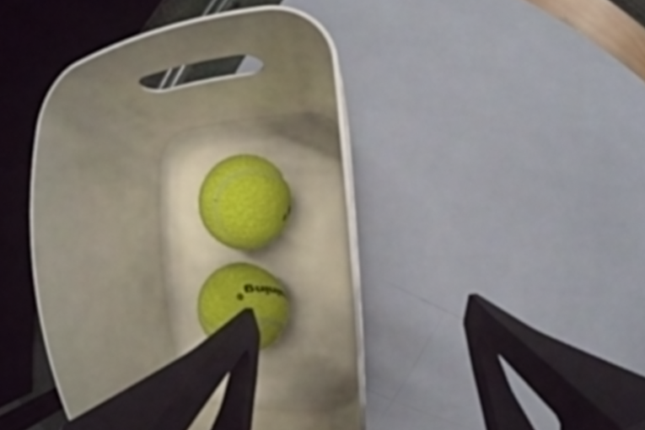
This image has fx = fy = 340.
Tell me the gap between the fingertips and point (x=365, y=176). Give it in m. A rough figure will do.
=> ~0.17 m.
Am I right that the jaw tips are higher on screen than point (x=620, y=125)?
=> Nope.
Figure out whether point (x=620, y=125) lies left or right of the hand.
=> Right.
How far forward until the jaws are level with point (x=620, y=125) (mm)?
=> ~179 mm.
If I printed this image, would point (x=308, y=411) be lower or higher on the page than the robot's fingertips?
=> Lower.
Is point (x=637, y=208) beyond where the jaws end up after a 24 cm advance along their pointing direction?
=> Nope.
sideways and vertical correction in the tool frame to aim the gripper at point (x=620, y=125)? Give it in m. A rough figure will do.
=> Right: 0.26 m and up: 0.04 m.
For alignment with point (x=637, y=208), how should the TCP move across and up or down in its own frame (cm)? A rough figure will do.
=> Right: 27 cm and down: 3 cm.
